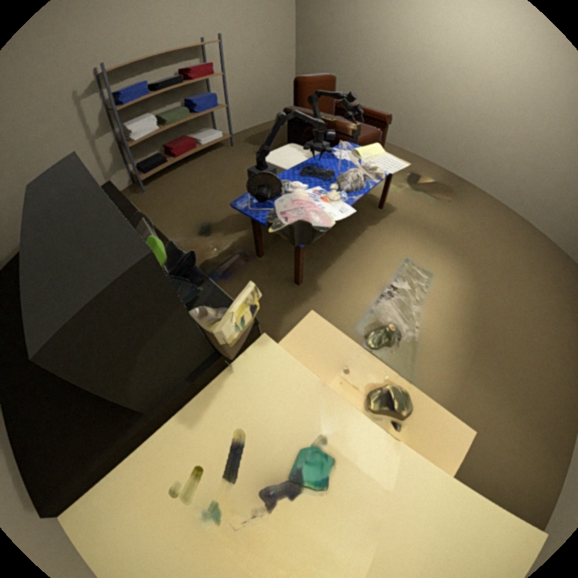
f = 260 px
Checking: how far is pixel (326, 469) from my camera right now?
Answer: 3.0 ft
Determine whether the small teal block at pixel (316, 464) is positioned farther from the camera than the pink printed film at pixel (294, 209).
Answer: nope
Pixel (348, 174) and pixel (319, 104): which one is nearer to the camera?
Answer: pixel (348, 174)
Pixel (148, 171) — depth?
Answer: 7.3 ft
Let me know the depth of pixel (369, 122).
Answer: 7.3 ft
